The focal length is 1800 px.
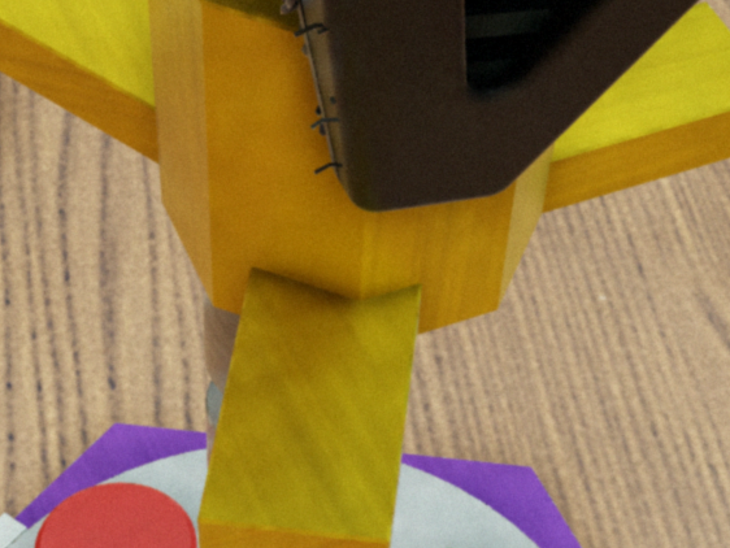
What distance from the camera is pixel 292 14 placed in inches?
5.71

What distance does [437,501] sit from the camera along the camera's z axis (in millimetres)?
320

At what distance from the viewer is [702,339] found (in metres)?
0.392

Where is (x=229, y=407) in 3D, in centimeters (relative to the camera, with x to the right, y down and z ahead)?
(-1.2, 1.2, 15.6)

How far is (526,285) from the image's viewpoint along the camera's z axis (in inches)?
15.78

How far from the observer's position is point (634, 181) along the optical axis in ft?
0.611

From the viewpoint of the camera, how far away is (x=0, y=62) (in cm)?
19.3

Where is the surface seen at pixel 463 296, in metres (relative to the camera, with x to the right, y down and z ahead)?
(0.009, 0.002, 0.171)

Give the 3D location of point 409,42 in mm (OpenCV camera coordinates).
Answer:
(3, -17, 129)

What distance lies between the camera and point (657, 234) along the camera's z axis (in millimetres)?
414

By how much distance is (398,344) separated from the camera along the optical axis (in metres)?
0.162

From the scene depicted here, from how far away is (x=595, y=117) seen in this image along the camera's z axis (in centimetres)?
18.2
